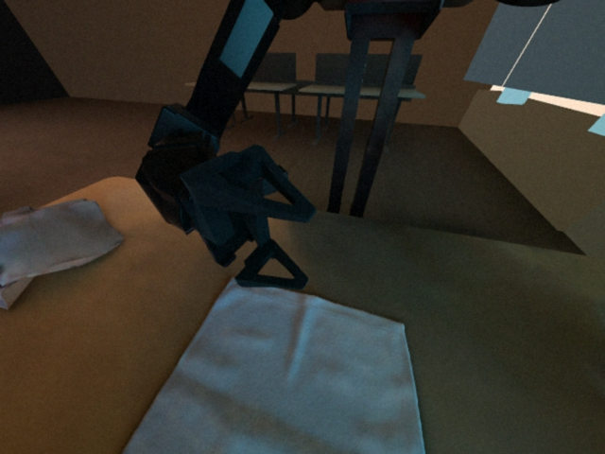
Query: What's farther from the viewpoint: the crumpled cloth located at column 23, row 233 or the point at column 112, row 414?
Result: The crumpled cloth located at column 23, row 233.
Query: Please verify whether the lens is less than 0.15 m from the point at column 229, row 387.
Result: No.
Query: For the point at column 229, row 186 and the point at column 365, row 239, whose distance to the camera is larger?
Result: The point at column 365, row 239.
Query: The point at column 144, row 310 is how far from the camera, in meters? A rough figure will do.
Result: Around 0.30 m.
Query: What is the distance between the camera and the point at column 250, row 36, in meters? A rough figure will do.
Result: Around 0.34 m.
